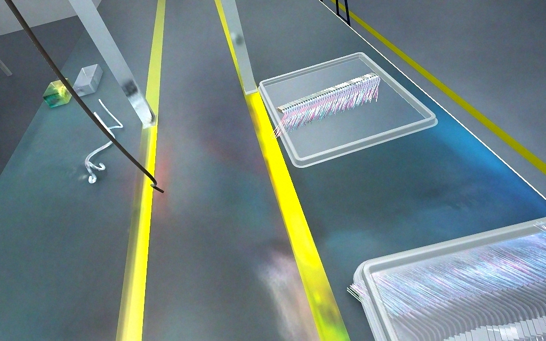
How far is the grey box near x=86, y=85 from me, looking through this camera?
1.106 metres
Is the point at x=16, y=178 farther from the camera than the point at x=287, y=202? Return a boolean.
true
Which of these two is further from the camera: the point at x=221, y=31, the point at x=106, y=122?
the point at x=221, y=31
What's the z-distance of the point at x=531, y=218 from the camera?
0.518 metres
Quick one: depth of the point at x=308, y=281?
0.509 metres
